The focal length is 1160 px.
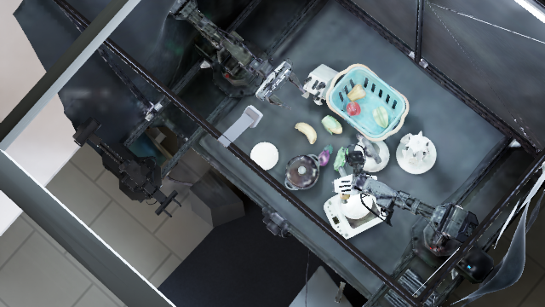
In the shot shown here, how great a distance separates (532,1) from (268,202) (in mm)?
1436

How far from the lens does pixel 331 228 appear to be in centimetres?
272.7

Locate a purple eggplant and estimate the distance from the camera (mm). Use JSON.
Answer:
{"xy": [322, 155], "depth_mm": 4052}

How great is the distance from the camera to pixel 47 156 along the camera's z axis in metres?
4.234

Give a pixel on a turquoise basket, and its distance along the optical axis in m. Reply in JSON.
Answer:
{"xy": [368, 127], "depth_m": 4.086}

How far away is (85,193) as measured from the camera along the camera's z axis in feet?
16.211

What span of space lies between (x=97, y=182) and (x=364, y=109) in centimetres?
139.0

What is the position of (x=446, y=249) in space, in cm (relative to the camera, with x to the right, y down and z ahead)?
(58.1, 32.0, 387.4)

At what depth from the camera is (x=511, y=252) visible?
3.719m

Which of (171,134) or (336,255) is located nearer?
(336,255)

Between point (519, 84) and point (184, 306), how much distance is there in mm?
1877

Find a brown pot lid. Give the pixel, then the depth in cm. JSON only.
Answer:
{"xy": [307, 170], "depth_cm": 401.1}

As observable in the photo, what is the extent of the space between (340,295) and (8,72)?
1.475 m

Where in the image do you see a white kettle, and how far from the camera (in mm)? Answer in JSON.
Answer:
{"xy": [383, 161], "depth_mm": 4011}

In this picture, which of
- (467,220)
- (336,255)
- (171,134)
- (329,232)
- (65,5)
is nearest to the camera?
(329,232)

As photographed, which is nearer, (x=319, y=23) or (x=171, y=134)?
(x=319, y=23)

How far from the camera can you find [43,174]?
4222mm

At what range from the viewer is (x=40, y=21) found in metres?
3.078

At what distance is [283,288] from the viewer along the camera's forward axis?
475.0 centimetres

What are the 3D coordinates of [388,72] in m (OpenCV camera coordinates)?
(0.413, -0.289, 4.122)

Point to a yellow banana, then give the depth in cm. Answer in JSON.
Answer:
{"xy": [302, 125], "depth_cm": 408.2}

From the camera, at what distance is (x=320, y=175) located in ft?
13.358
